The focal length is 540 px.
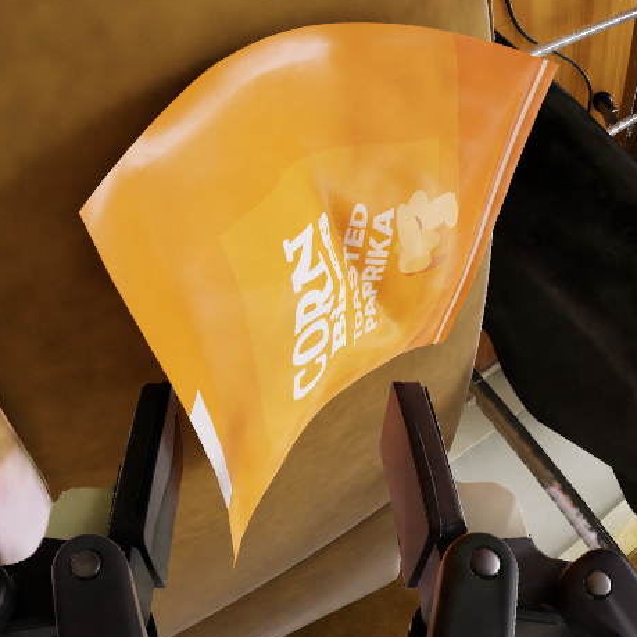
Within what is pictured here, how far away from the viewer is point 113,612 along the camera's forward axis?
0.061m

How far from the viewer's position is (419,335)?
0.204 m

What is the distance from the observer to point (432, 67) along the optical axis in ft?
0.389

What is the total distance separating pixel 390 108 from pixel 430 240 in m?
0.045

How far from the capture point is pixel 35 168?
90mm

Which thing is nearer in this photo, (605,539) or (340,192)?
(340,192)

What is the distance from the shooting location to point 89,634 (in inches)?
2.26

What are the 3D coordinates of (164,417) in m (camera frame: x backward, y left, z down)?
(-0.095, 0.028, 0.018)

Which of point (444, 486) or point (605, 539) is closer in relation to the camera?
point (444, 486)

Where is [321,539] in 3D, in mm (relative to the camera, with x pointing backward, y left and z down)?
(-379, -4, 165)

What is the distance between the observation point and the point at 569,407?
1.402ft

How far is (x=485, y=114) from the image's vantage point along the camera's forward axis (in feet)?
0.440

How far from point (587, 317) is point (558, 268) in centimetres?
3.8

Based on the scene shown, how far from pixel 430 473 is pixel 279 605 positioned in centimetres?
51.3

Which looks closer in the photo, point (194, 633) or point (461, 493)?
point (461, 493)

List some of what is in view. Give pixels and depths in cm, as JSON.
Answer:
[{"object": "orange packet", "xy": [307, 258], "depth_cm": 11.8}]

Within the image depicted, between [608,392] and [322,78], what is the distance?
331 millimetres

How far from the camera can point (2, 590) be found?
0.061 metres
